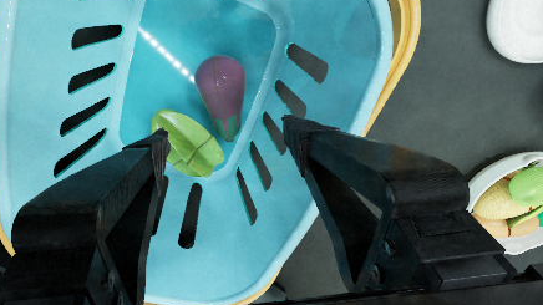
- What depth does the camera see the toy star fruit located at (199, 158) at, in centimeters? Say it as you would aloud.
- twenty-eight centimetres
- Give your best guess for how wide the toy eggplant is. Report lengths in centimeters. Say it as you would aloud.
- three centimetres
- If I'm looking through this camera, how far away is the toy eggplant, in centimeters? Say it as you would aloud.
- twenty-four centimetres
